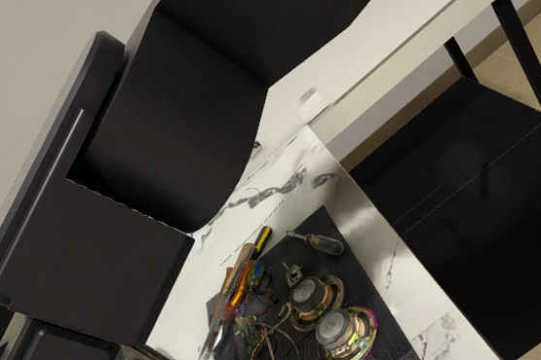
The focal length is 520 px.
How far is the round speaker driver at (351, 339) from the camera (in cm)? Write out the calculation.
Actual span ≈ 7.2 cm
Edge pixels: (316, 339), (376, 339)
Apparent span = 376 - 316 = 60 px
Depth = focal length * actual span / apparent span = 520 * 7.2 / 60 = 62.4 cm
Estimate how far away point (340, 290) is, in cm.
69.4
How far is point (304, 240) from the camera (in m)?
0.834
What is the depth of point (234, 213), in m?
1.063
